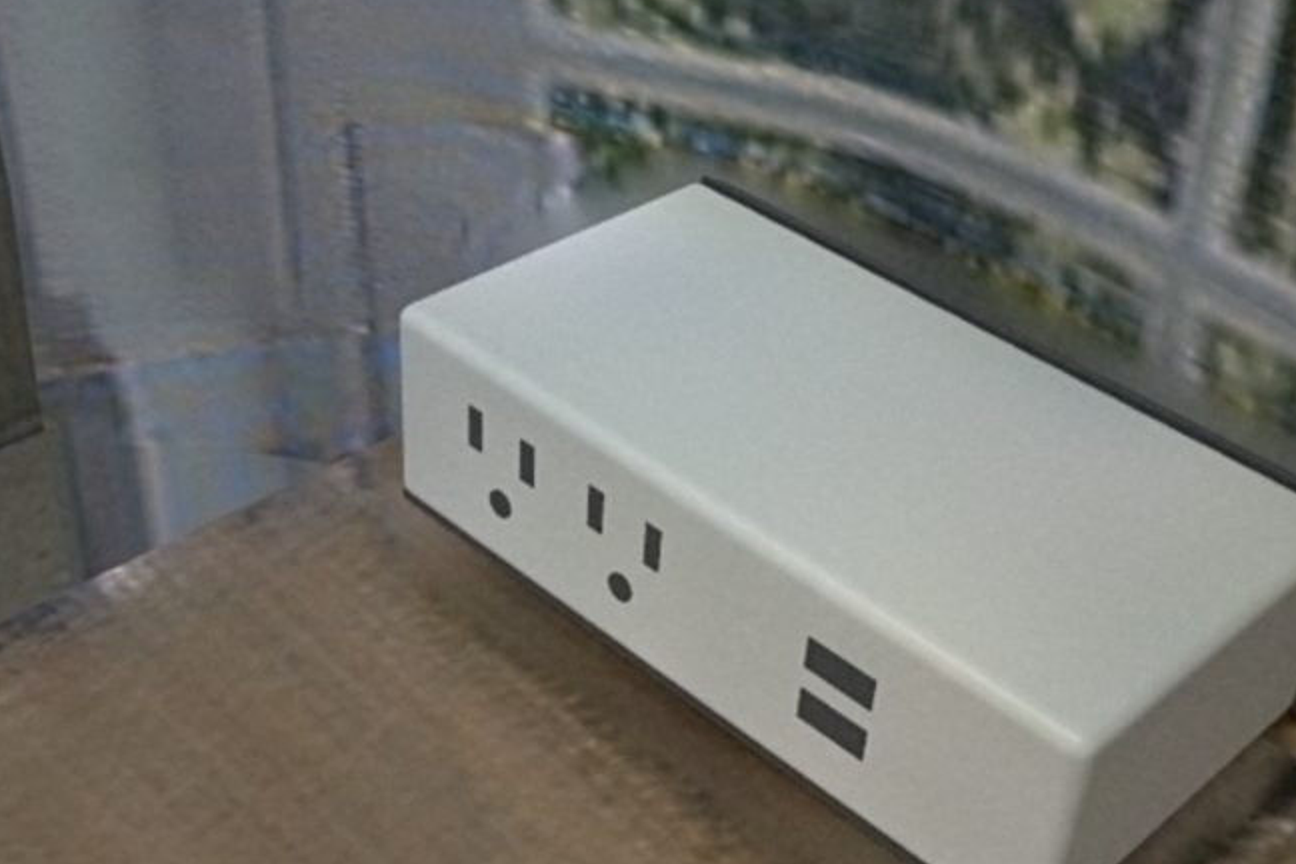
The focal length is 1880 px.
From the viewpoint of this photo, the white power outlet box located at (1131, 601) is 26.6cm away.
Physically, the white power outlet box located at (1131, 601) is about 14.4cm in length.
